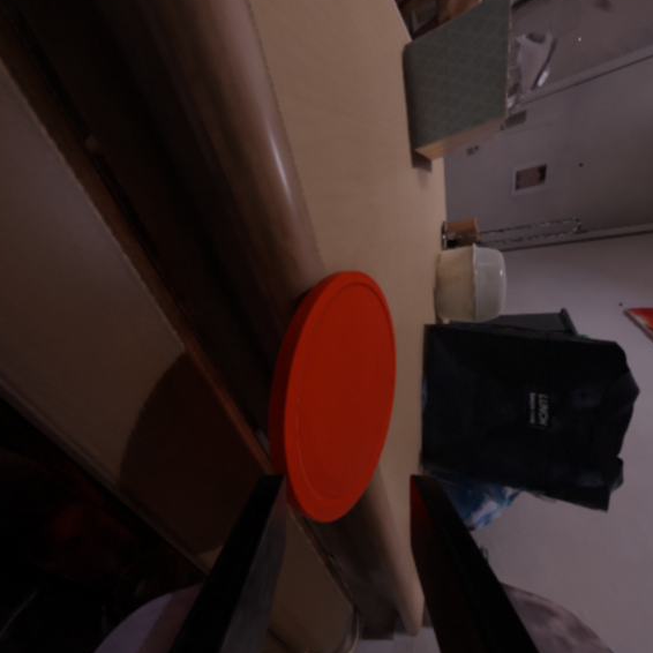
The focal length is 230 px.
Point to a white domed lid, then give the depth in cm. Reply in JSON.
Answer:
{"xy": [489, 297], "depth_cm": 47.4}

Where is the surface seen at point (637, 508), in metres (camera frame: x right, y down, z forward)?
(0.652, 0.373, 0.442)

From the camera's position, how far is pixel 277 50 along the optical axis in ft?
0.320

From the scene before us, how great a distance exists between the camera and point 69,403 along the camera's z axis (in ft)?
0.377

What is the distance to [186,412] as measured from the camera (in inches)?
6.10

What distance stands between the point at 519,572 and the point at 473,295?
545 millimetres

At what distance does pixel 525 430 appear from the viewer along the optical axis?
332mm

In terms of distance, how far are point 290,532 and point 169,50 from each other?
0.361 m

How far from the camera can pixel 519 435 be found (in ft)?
1.094

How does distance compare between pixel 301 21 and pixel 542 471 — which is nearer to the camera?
pixel 301 21

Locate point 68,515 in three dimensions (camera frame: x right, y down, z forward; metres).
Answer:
(-0.185, 0.135, 0.189)

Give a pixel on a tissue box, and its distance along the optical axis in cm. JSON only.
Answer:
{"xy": [478, 37], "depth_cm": 23.8}

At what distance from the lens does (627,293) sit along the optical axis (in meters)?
0.964

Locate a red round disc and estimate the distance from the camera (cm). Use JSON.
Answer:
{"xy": [339, 391], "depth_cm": 13.7}

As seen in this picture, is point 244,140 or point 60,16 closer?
point 244,140

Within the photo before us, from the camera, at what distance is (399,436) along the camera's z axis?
0.911ft

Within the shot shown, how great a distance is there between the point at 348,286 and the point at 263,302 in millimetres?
63

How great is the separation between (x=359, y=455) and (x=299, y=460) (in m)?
0.072

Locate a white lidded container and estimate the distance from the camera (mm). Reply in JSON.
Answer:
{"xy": [462, 299], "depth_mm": 504}

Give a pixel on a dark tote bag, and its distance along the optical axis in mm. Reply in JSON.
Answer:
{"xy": [474, 397], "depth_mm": 356}

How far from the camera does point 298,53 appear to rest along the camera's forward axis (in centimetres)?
10.9

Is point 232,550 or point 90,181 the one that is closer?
point 232,550
